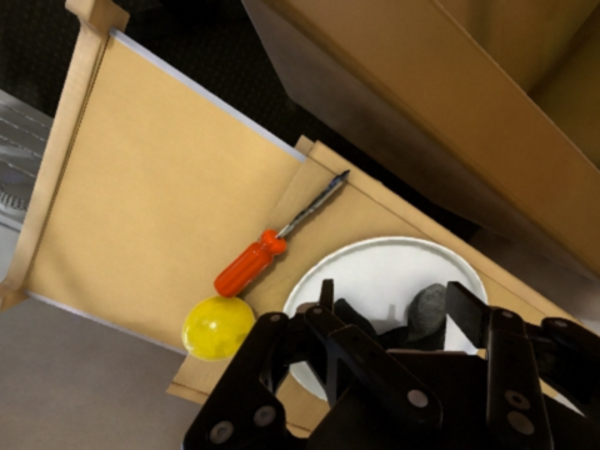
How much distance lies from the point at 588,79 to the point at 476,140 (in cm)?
34.4

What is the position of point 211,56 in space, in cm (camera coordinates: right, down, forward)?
(-28.3, -57.9, 85.3)

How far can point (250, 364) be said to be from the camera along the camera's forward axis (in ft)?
0.262

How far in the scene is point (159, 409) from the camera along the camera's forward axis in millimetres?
419

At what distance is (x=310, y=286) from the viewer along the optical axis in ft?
0.912

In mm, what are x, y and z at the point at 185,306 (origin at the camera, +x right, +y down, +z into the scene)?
(-152, 115, 355)

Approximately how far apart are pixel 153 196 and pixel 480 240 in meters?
1.029

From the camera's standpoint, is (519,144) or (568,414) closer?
(568,414)

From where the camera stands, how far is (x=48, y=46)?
0.896 m

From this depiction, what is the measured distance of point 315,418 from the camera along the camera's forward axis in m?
0.360

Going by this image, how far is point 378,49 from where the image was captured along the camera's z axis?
22.9 centimetres

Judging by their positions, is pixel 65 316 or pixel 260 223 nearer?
pixel 260 223

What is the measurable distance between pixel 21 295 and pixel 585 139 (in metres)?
0.849

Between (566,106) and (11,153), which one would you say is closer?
(566,106)

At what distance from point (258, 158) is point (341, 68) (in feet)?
0.449

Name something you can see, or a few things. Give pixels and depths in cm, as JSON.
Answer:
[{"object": "orange screwdriver", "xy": [233, 279], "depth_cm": 25.7}]

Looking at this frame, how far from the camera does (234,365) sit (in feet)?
0.263

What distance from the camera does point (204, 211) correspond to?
0.306m
